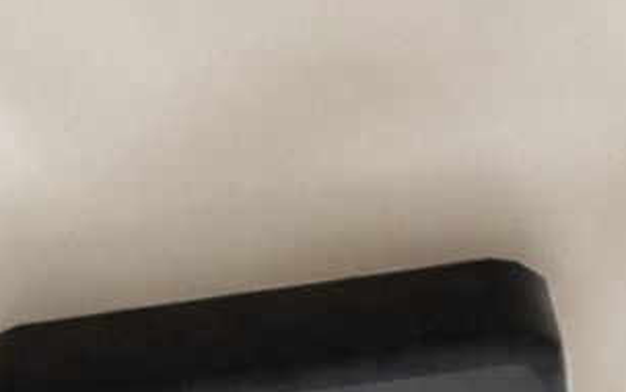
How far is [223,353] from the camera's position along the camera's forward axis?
9.7 centimetres

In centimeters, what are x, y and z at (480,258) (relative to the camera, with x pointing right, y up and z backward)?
(1.1, -0.4, -10.2)

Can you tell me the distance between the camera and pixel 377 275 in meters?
0.102

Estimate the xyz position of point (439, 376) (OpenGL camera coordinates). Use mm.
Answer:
(8, -11, -96)

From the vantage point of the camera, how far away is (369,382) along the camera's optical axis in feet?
0.314

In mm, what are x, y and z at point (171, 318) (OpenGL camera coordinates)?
(-9, -8, -101)

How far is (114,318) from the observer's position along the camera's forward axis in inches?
4.01

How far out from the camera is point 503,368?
0.313 feet

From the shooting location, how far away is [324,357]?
0.096 m

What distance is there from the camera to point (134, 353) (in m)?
0.099

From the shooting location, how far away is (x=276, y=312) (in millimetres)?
100

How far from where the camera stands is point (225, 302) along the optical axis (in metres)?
0.102
